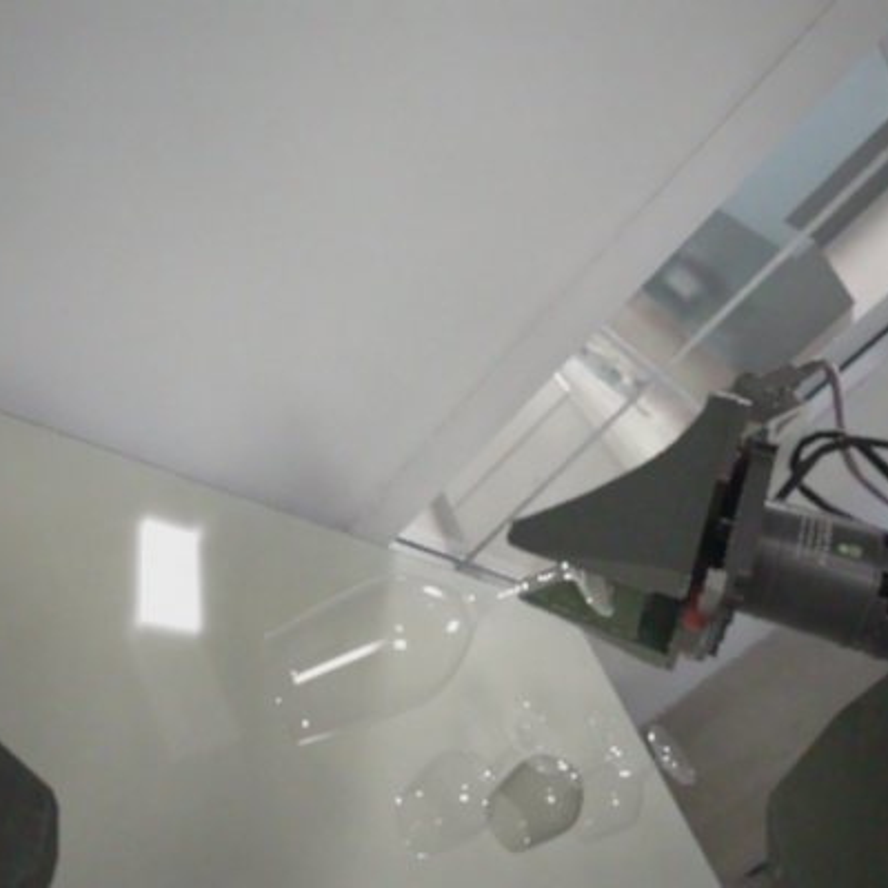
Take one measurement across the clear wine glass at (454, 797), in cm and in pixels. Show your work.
Actual size ≈ 13.1 cm
Endpoints: (403, 838), (548, 723)
Apparent size = √((548 - 403)² + (838 - 723)²) = 185 px
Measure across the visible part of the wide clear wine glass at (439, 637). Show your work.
Actual size ≈ 4.9 cm
Endpoints: (409, 575), (457, 673)
Apparent size = √((457 - 409)² + (673 - 575)²) = 109 px
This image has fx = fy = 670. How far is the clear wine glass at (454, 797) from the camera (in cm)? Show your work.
Depth = focal length × actual size / apparent size = 670 × 13.1 / 185 = 47.4 cm
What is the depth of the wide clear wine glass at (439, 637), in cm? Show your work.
Depth = focal length × actual size / apparent size = 670 × 4.9 / 109 = 30.1 cm
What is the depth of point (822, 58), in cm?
53.8
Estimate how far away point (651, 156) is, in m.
0.553
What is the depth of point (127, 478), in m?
0.547
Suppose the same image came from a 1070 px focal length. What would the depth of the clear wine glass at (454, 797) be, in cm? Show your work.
Depth = focal length × actual size / apparent size = 1070 × 13.1 / 185 = 75.8 cm
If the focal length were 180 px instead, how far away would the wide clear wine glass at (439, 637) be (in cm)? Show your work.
Depth = focal length × actual size / apparent size = 180 × 4.9 / 109 = 8.1 cm
